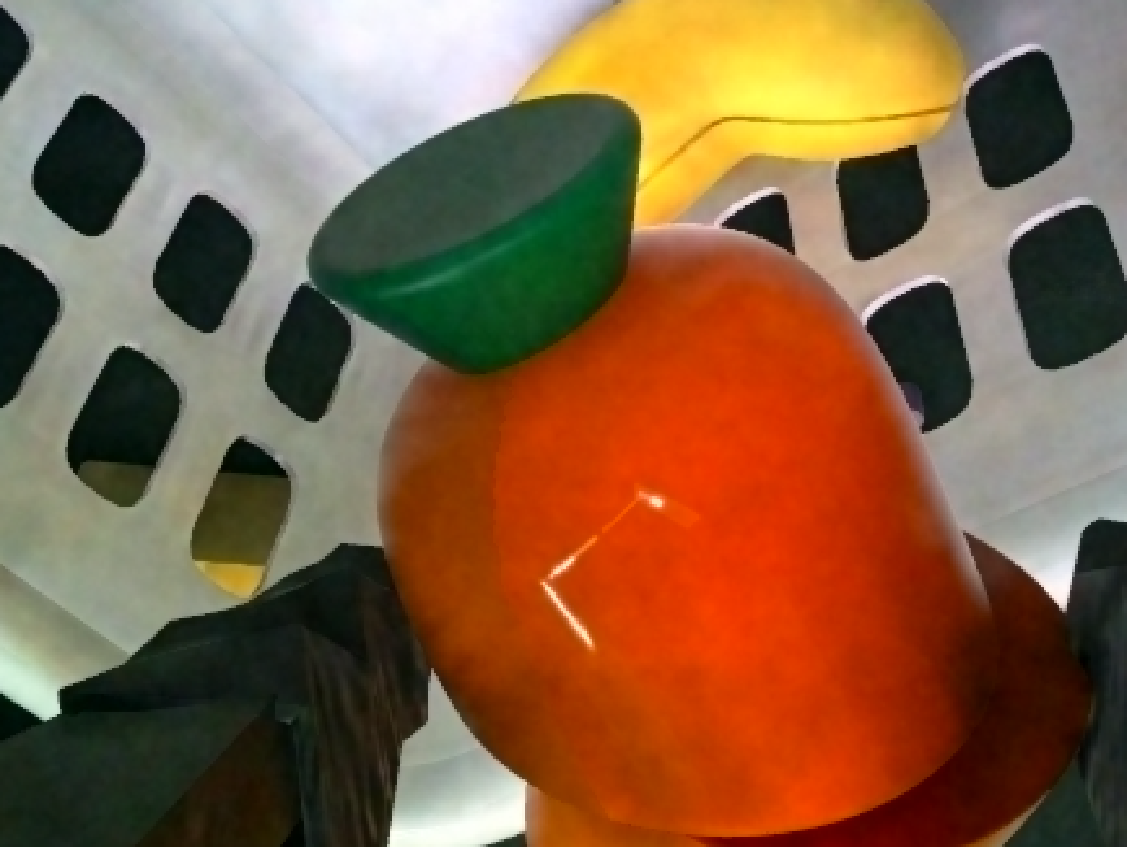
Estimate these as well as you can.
how wide is the orange toy near 751,528, more than 5.5cm?
=> Nope.
I need the actual distance from the orange toy near 751,528 to the yellow toy banana near 712,61, not the on-screen one. No need to be exact.
=> Around 17cm.
Say the depth of the orange toy near 751,528. No need to be exact.
=> Around 9cm.
Along its longest axis, how long is the orange toy near 751,528? No need to be exact.
=> Around 5cm.
